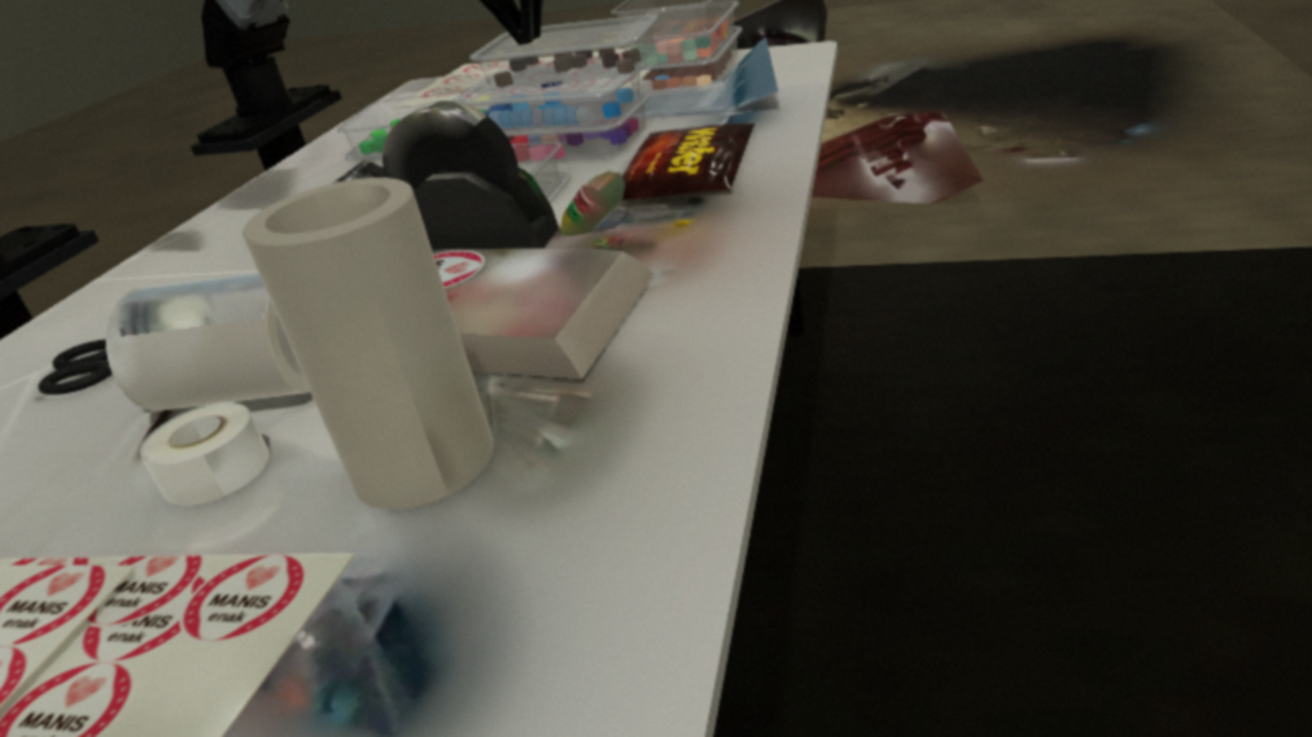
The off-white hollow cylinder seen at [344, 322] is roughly 7.4 cm across.
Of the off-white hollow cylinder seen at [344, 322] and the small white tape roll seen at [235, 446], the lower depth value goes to the off-white hollow cylinder.
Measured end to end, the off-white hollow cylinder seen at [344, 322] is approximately 16.6 cm.
